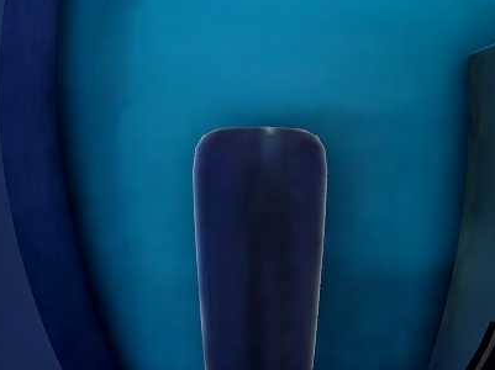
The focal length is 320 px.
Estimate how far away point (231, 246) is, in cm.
6.3
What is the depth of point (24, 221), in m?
0.074
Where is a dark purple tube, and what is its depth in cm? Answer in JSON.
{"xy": [252, 333], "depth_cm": 6.5}
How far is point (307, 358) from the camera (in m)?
0.072
